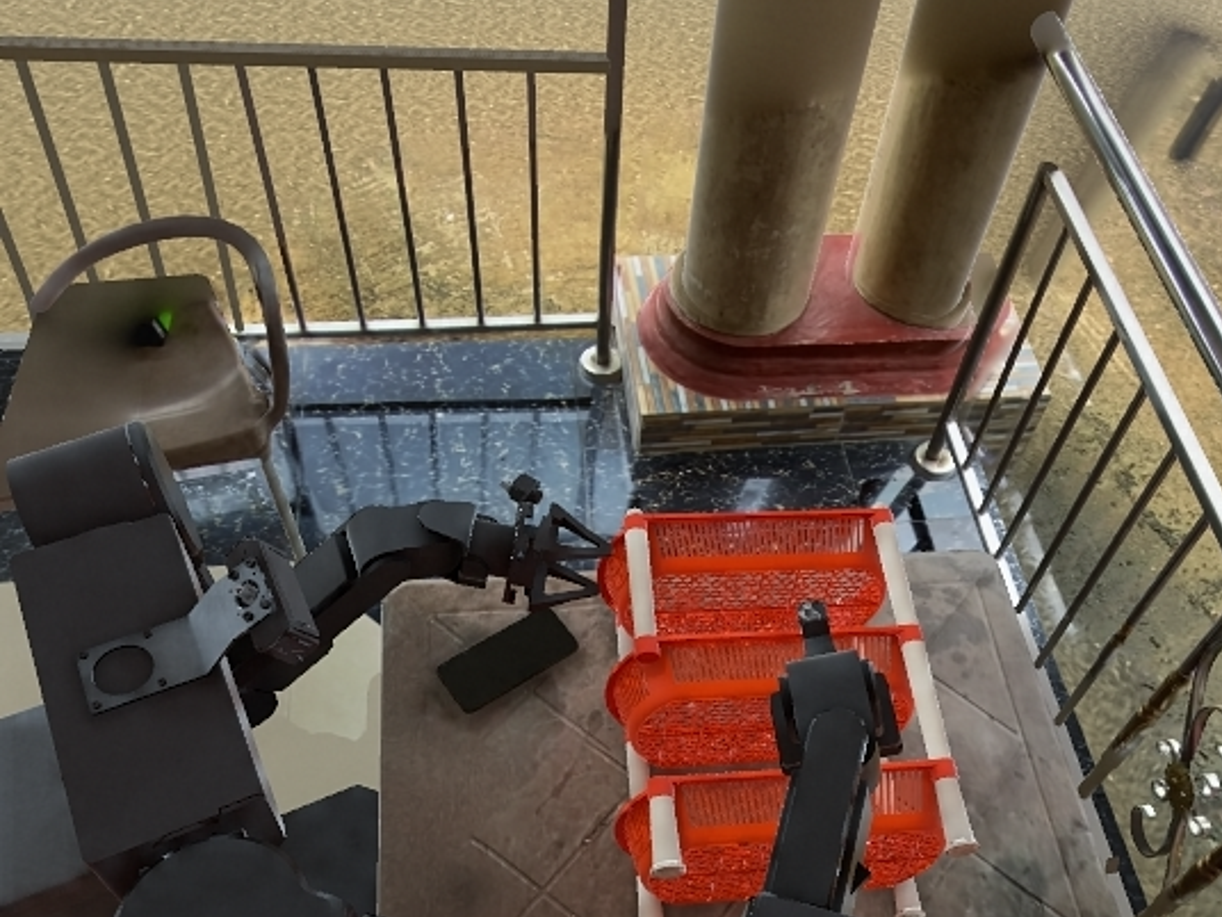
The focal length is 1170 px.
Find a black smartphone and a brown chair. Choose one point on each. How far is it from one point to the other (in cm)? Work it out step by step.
Black smartphone: at (482, 667), depth ≈ 139.8 cm
Brown chair: at (76, 366), depth ≈ 190.9 cm
Offset across the image ≈ 89.1 cm
Depth offset = 190.9 − 139.8 = 51.1 cm
Straight-line distance = √(offset across the image² + depth offset²) = √(89.1² + 51.1²) = 102.7 cm
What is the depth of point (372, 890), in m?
1.667
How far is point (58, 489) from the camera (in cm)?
89.8
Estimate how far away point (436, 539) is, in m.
1.187
